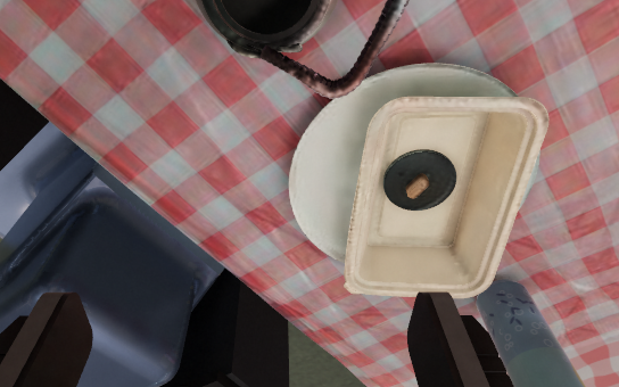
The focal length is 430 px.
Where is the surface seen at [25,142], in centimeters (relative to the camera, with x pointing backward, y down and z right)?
(-42.6, -5.2, -29.3)

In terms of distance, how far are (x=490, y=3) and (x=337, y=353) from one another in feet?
1.359

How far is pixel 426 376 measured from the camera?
4.14 inches

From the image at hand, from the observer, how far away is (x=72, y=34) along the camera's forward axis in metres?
0.302

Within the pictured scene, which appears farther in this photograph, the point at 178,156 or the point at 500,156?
the point at 178,156

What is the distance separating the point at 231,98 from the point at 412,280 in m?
0.222

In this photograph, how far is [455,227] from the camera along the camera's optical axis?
0.402 metres

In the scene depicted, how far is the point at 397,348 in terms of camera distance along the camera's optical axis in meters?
0.542

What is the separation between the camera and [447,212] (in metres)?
0.392

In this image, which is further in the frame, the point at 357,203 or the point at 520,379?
the point at 520,379

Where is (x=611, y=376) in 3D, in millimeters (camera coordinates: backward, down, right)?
(-595, 237, 390)

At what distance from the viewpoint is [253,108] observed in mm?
345

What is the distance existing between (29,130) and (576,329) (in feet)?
2.156

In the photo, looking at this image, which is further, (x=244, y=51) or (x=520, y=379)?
(x=520, y=379)

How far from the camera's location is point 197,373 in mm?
592

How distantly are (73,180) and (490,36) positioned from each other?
55.1 cm

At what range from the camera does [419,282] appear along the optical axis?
1.282ft
